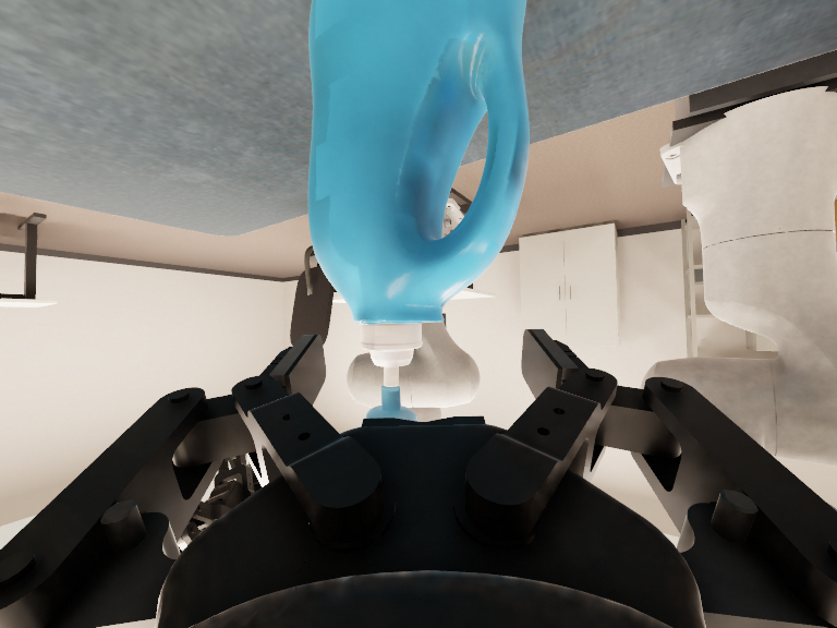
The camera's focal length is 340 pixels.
Horizontally, the blue detergent bottle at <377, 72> is offset from the gripper to the left.
Right now, the point at <434, 191> is 4.0 inches from the gripper tips.
To face the point at <183, 25> head-on, the hand should translate 7.3 inches to the left and 7.4 inches up.
The move that takes the tool tip to the point at <679, 91>, in its own frame, is 10.4 inches to the right, 6.4 inches up and 10.5 inches forward.
